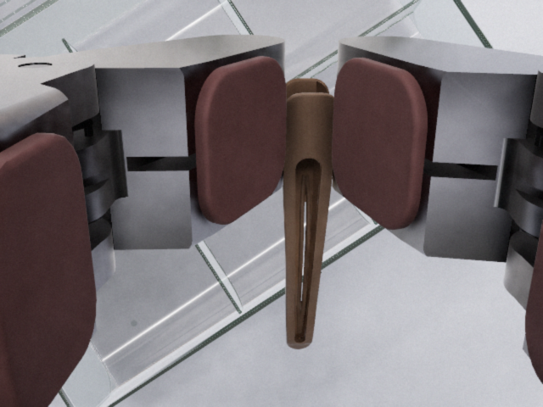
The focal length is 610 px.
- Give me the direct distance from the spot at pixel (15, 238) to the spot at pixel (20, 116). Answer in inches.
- 0.6 inches
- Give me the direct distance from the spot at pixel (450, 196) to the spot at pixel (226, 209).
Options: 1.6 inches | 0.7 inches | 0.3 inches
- 1.6 inches
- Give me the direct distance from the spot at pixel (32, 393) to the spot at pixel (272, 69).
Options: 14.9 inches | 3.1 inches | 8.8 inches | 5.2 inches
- 3.1 inches
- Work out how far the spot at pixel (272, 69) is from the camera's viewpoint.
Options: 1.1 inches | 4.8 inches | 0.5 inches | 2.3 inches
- 4.8 inches
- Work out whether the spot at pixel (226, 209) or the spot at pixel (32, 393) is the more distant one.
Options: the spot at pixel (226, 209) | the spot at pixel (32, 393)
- the spot at pixel (226, 209)
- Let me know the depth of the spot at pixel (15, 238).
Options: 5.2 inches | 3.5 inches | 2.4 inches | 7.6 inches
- 2.4 inches
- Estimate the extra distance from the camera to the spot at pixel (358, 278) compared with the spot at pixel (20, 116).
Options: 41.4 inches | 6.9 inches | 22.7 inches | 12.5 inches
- 6.9 inches
